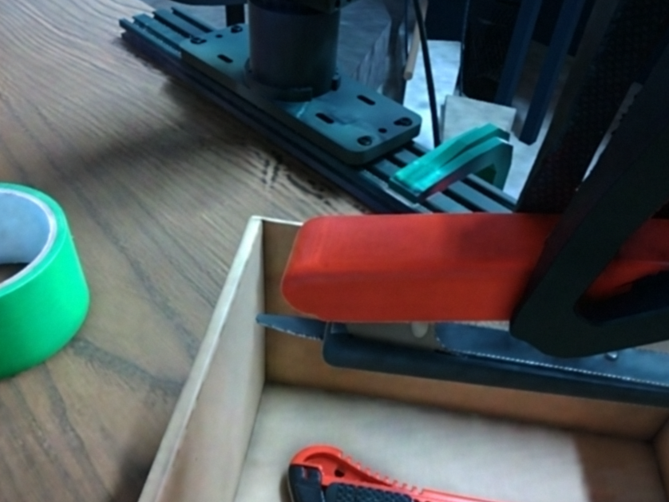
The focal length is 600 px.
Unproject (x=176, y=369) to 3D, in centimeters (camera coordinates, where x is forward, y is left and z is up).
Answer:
(28.8, 7.7, -5.7)

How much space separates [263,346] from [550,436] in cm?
13.7

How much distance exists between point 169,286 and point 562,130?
0.824 ft

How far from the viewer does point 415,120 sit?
16.19 inches

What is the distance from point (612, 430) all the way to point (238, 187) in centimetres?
26.1

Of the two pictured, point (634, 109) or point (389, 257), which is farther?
point (389, 257)

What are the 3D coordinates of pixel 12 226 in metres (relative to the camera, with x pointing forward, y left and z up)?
(0.317, 0.170, 0.013)

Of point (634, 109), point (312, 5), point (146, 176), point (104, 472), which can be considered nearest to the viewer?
point (634, 109)

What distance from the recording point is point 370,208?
0.392 m

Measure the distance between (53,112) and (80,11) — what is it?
0.194 metres

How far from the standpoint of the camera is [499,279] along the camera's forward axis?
0.119 meters

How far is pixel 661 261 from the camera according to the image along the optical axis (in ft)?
0.380

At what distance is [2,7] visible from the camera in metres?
0.588

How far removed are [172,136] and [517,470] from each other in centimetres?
32.4

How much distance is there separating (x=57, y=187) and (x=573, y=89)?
0.349 metres

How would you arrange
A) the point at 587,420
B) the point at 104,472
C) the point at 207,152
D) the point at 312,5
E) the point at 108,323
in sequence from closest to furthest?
the point at 104,472
the point at 587,420
the point at 108,323
the point at 312,5
the point at 207,152

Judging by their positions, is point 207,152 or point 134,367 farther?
point 207,152

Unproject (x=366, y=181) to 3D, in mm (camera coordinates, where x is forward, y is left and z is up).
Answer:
(386, -21, 44)

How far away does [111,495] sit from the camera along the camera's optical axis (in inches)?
9.45

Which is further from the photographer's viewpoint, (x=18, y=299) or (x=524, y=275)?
(x=18, y=299)

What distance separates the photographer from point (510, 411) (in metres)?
0.274

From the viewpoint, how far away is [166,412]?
0.270 meters

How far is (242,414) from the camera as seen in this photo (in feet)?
0.767
